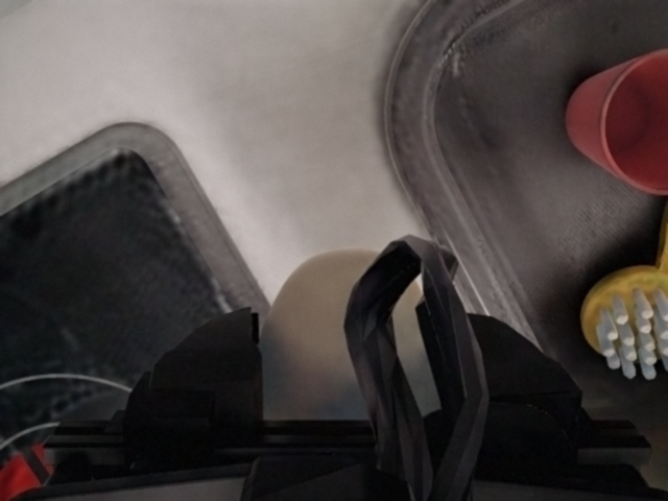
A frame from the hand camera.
true distance pixel (126, 227) to pixel (495, 51) (centimetres) ... 14.3
range to pixel (126, 227) (centimetres) ... 20.7
viewer distance to pixel (284, 111) (centimetres) ... 20.5
depth order pixel (364, 75) vs pixel (495, 51) - farther ... pixel (495, 51)
